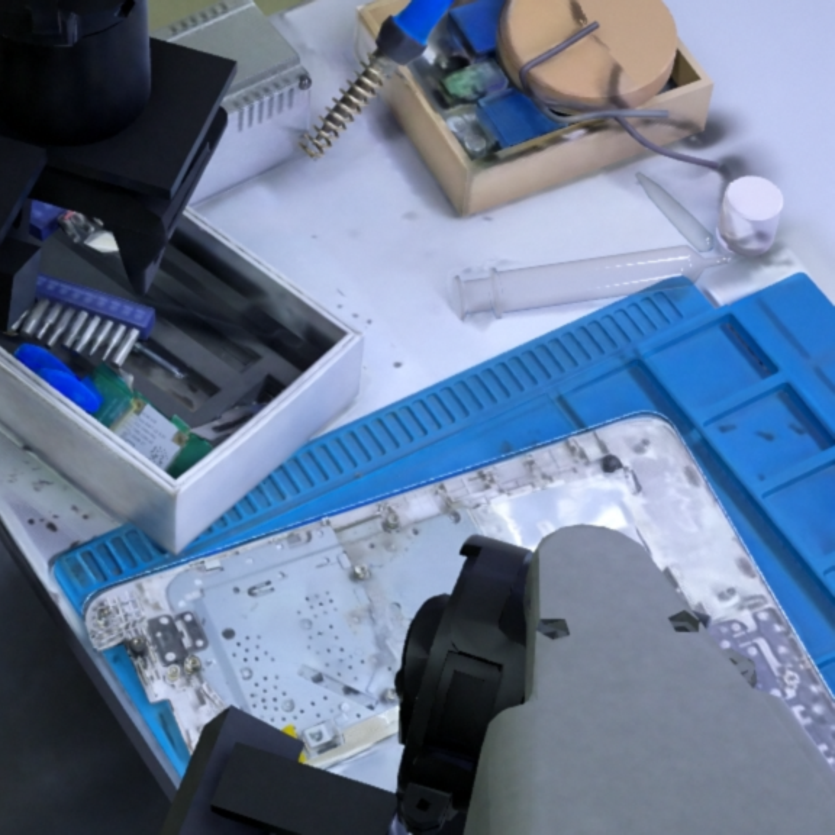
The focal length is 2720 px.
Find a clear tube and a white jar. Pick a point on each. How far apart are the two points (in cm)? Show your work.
Clear tube: pixel (637, 277), depth ≈ 109.9 cm
White jar: pixel (737, 235), depth ≈ 112.0 cm
Offset across the image ≈ 4.8 cm
Depth offset = 112.0 - 109.9 = 2.1 cm
Distance = sqrt(offset across the image^2 + depth offset^2) = sqrt(4.8^2 + 2.1^2) = 5.2 cm
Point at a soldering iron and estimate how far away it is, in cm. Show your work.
Location: (400, 38)
Edge pixels: (385, 19), (426, 42)
Apparent span = sqrt((426 - 385)^2 + (42 - 19)^2) = 47 px
True span ≈ 1.9 cm
Distance = focal length * true span / apparent span = 2720 * 1.9 / 47 = 110.0 cm
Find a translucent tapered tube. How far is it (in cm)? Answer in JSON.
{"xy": [655, 192], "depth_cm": 114.1}
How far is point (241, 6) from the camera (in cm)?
113.4
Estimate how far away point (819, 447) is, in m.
1.071
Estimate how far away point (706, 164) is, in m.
1.150
